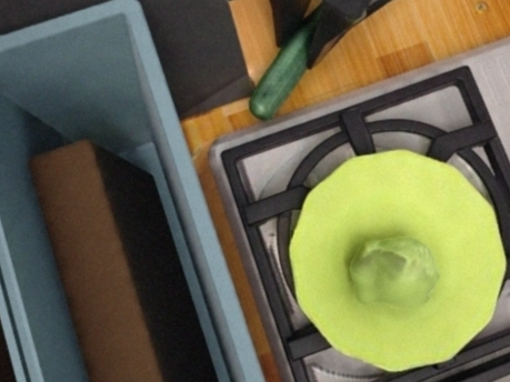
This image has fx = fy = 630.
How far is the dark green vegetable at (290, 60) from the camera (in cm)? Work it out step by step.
Real size: about 1.8 cm
Opposite edges: (278, 52), (306, 70)
Size in the image = sqrt((306 - 278)^2 + (70 - 52)^2) = 33 px
Depth = focal length * real size / size in the image = 630 * 1.8 / 33 = 34.4 cm
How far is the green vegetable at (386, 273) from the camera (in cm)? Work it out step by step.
Real size: about 3.8 cm
Opposite edges: (350, 273), (440, 273)
Size in the image = 440 - 350 = 90 px
Depth = focal length * real size / size in the image = 630 * 3.8 / 90 = 26.6 cm
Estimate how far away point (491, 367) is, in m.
0.296
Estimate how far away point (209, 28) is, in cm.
22.8
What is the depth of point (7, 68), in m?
0.178
